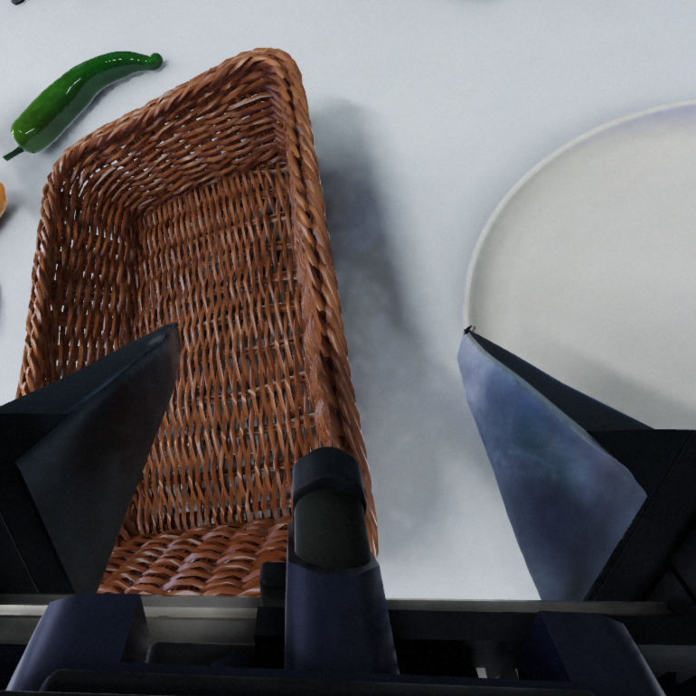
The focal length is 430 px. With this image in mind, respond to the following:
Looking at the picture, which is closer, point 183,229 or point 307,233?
point 307,233

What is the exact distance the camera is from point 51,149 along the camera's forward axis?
1.238ft

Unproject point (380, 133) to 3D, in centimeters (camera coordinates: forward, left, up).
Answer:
(26.9, -2.0, 14.0)

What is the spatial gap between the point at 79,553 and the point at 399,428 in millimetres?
161

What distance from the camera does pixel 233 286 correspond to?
0.837 ft

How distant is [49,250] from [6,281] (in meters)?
0.15

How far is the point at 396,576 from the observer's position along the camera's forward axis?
0.696ft

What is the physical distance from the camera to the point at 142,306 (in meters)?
0.28

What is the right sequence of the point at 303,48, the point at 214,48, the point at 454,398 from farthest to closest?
the point at 214,48 → the point at 303,48 → the point at 454,398

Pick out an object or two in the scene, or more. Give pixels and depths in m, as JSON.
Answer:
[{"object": "green vegetable", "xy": [72, 98], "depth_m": 0.356}, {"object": "brown wicker basket", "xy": [236, 543], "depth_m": 0.207}]

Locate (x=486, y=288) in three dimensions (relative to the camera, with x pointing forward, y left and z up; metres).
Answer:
(0.213, -0.067, 0.030)

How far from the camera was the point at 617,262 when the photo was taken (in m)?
0.21

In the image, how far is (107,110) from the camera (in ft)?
1.20

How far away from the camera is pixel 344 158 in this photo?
0.896 ft

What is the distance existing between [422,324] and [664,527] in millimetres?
169

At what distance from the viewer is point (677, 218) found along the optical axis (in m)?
0.20

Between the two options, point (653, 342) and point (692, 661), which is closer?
point (692, 661)

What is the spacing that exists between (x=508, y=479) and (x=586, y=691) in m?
0.07
